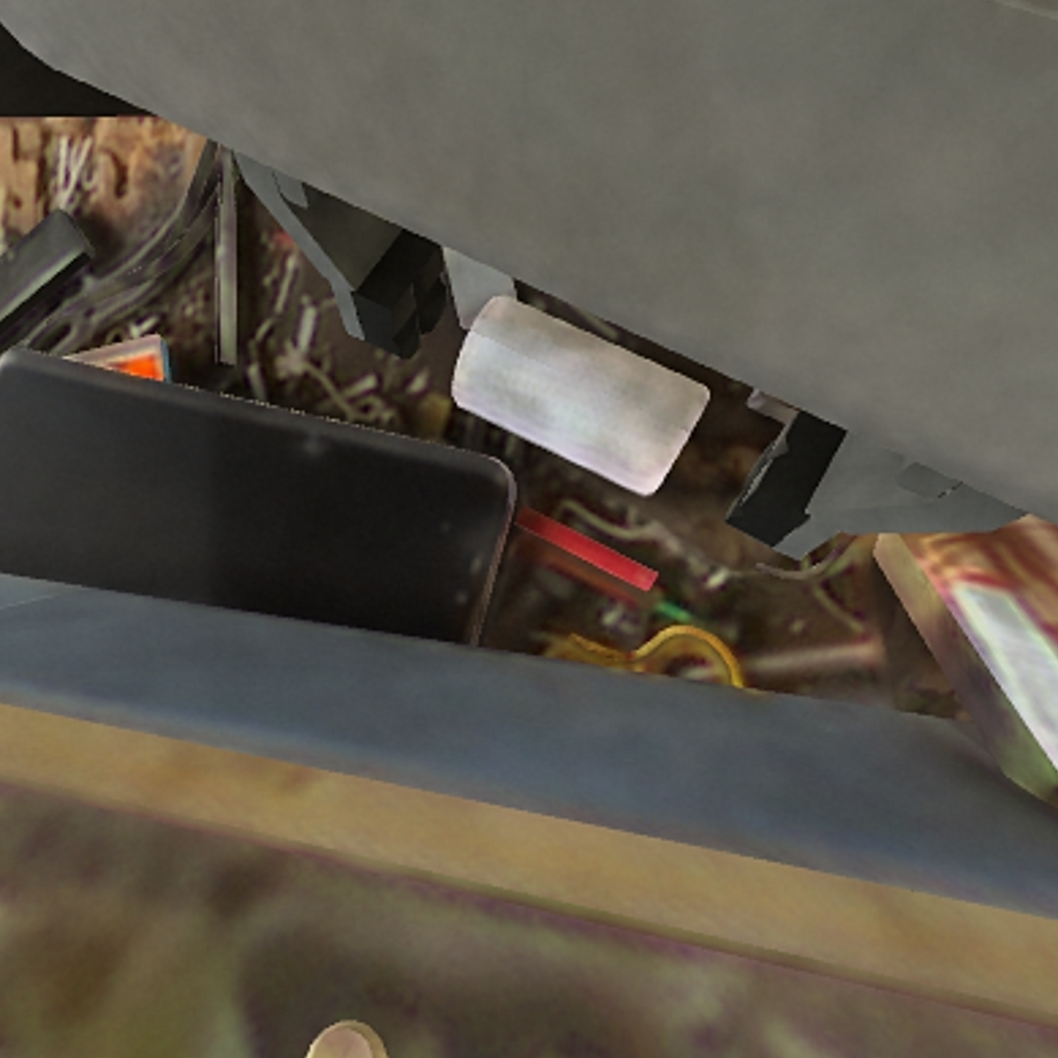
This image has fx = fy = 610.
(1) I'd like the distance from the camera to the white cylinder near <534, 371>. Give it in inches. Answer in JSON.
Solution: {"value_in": 5.5}
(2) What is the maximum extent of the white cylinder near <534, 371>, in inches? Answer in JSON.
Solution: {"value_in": 2.2}
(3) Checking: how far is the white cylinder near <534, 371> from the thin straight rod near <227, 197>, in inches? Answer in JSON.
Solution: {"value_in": 4.4}
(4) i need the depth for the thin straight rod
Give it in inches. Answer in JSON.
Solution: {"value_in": 7.0}
